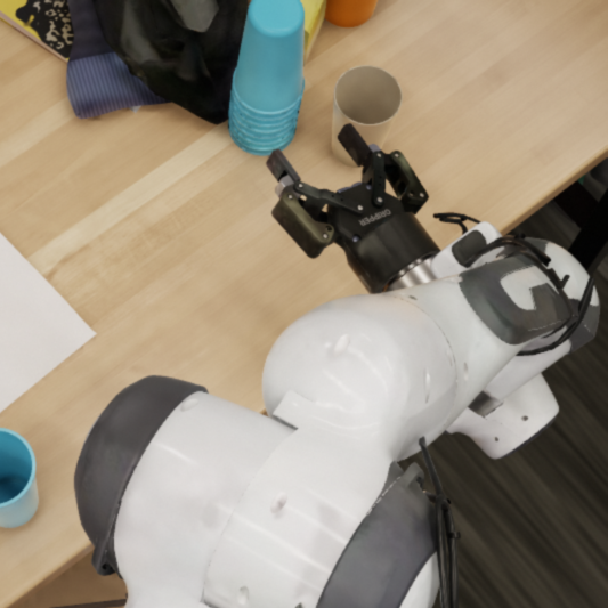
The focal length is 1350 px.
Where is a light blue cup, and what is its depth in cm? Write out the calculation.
Position in the image: (274, 89)
Edges: (238, 57), (303, 57)
Size in pixels = 303 − 238 = 65 px
Real size ≈ 6.7 cm
Depth = focal length × real size ÷ size in pixels = 1350 × 6.7 ÷ 65 = 139.2 cm
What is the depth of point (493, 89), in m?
1.544
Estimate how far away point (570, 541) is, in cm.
242.6
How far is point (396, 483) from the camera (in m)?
0.733
